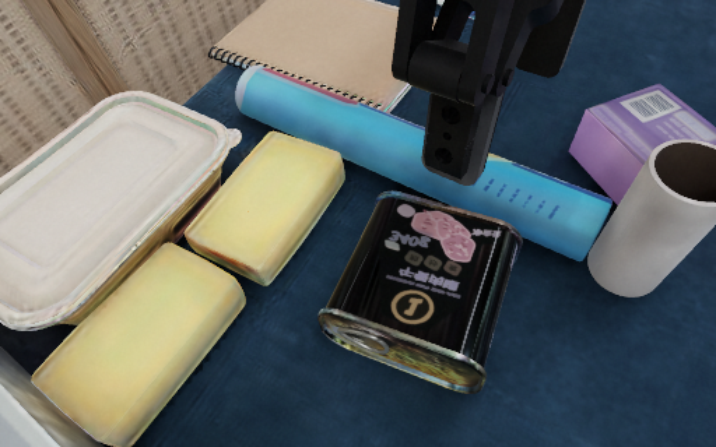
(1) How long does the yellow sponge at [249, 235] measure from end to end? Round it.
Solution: 0.11 m.
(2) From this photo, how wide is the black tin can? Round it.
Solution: 0.09 m.
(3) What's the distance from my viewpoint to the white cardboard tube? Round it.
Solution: 0.27 m.
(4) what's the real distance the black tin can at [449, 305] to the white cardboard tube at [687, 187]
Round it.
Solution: 0.15 m.
